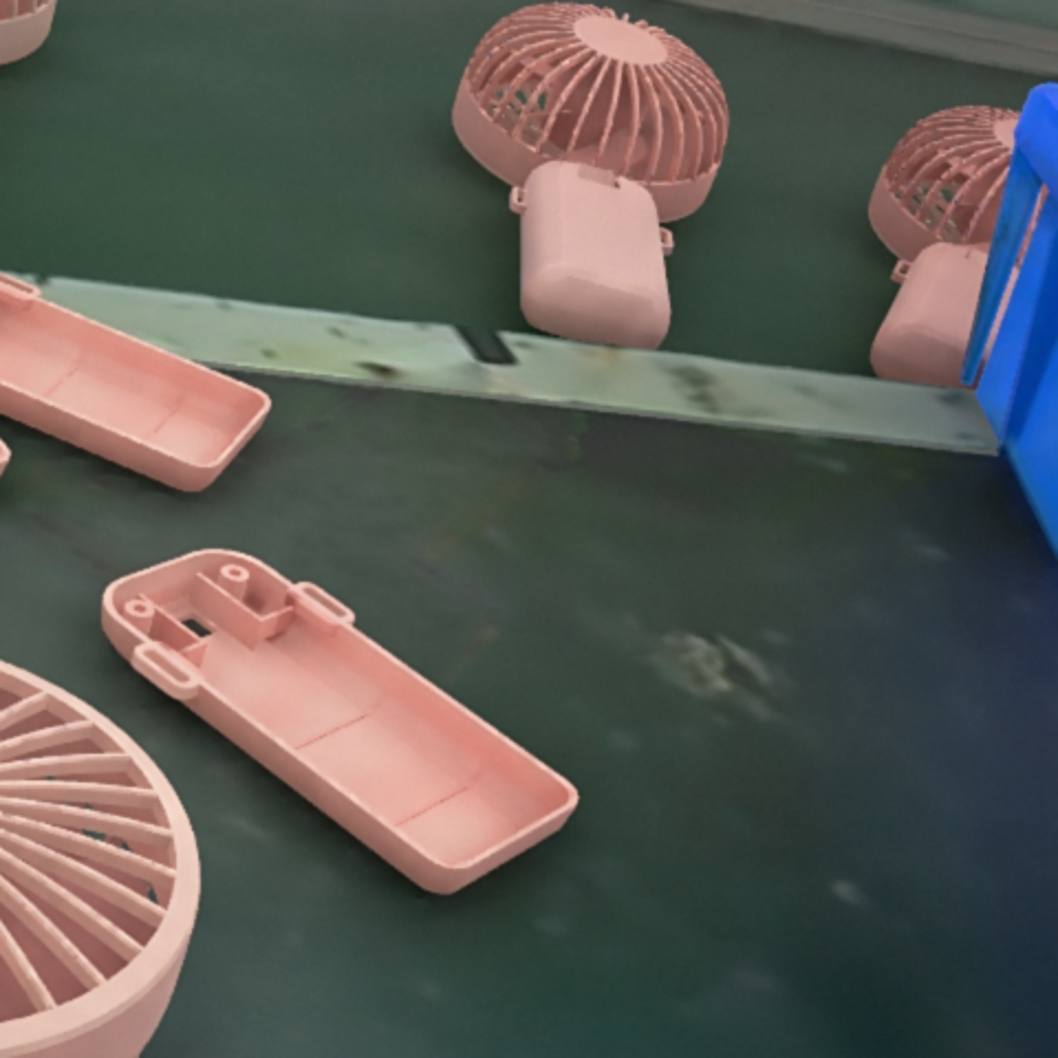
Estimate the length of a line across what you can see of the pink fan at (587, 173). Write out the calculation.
Real size ≈ 8.2 cm
Opposite edges: (456, 132), (698, 208)
Size in the image = √((698 - 456)² + (208 - 132)²) = 254 px
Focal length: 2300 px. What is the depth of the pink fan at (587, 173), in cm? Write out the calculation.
Distance = focal length · real size / size in the image = 2300 · 8.2 / 254 = 74.3 cm
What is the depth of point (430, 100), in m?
0.793
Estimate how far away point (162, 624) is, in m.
0.437
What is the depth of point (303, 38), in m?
0.812
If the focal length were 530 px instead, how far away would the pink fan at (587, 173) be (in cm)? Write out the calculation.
Distance = focal length · real size / size in the image = 530 · 8.2 / 254 = 17.1 cm
